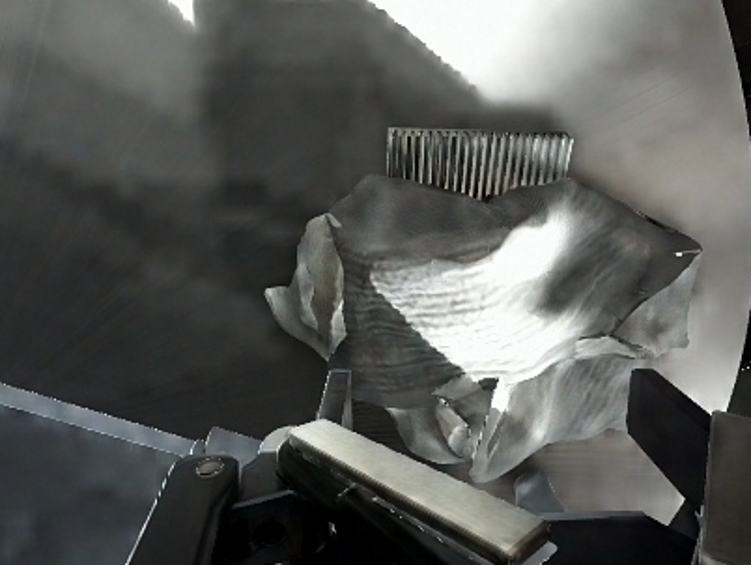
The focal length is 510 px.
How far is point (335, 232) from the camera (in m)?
0.203
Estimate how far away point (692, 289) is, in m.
0.269
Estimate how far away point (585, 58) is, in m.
0.211
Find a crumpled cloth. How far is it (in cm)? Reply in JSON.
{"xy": [475, 343], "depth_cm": 19.5}
